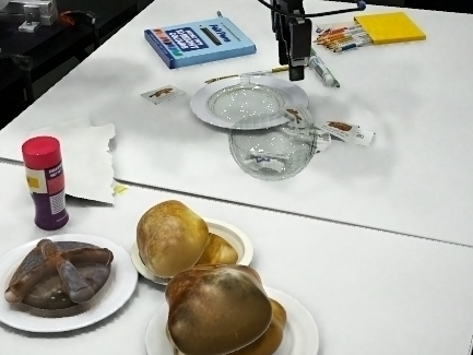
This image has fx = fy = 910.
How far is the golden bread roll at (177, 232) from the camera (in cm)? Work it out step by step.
Physical span ~ 8.9 cm
Opposite edges: (139, 255), (203, 218)
Span in pixels = sqrt((203 - 139)**2 + (255 - 218)**2) = 74 px
Depth = focal length * physical span / span in pixels = 910 * 8.9 / 74 = 109.4 cm
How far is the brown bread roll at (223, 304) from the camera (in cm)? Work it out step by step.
Physical span ~ 10.7 cm
Opposite edges: (167, 324), (265, 291)
Span in pixels = sqrt((265 - 167)**2 + (324 - 291)**2) = 103 px
Depth = focal length * physical span / span in pixels = 910 * 10.7 / 103 = 94.5 cm
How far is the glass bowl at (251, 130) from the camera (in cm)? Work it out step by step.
Physical span ~ 12.0 cm
Opposite edges: (229, 146), (316, 146)
Span in pixels = 316 - 229 = 87 px
Depth = focal length * physical span / span in pixels = 910 * 12.0 / 87 = 125.5 cm
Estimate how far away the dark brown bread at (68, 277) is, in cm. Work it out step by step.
Physical span ~ 11.0 cm
Opposite edges: (18, 267), (104, 284)
Span in pixels = sqrt((104 - 18)**2 + (284 - 267)**2) = 88 px
Depth = focal length * physical span / span in pixels = 910 * 11.0 / 88 = 113.8 cm
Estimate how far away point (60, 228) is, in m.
1.213
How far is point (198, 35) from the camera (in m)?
1.690
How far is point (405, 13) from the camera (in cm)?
175.3
